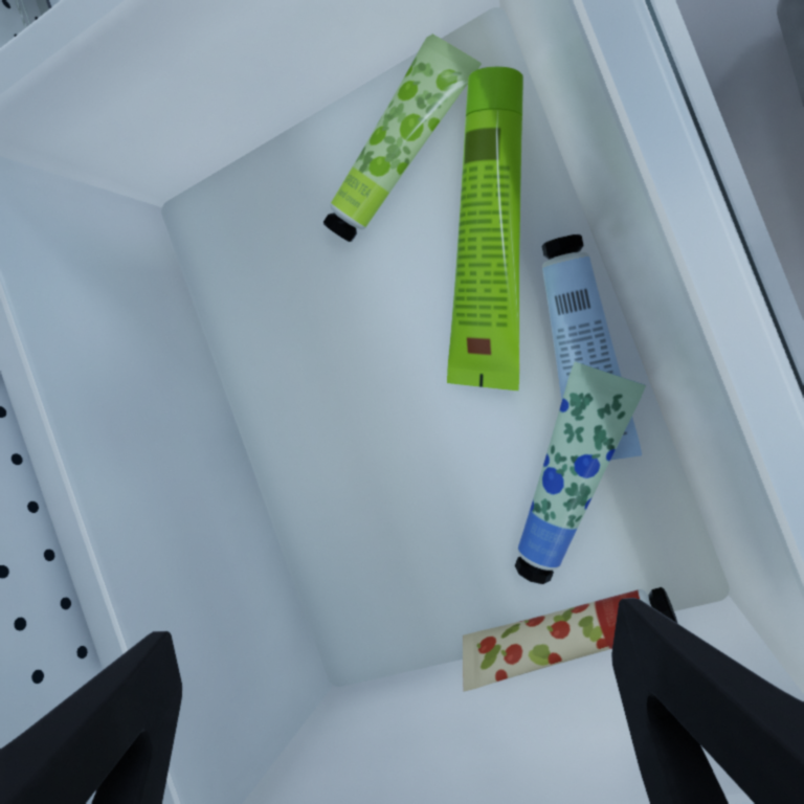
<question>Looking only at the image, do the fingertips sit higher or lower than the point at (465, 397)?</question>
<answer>In the image, the fingertips appear lower than the point at (465, 397).</answer>
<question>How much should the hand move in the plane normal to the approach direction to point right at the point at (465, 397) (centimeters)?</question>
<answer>Go 4.5 centimeters to the right and 7.0 centimeters down.</answer>
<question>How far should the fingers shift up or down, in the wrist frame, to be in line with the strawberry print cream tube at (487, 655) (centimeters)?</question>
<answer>Moving 19.3 centimeters down aligns it.</answer>
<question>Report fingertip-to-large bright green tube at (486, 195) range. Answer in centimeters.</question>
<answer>My estimate: 27.1 centimeters.</answer>
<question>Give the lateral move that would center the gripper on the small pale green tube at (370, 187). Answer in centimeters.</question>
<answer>Looks like 0.7 centimeters to the left.</answer>
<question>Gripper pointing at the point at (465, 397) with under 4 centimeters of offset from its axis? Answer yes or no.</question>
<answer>No</answer>
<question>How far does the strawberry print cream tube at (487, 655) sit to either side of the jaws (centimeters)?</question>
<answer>5.3 centimeters to the right or so.</answer>
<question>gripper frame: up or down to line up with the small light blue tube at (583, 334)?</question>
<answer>Go down.</answer>
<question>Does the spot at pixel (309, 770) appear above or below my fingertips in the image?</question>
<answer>The spot at pixel (309, 770) appears below the fingertips in the image.</answer>
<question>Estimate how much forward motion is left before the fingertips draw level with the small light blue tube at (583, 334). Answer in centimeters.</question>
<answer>About 22.7 centimeters, forward only.</answer>
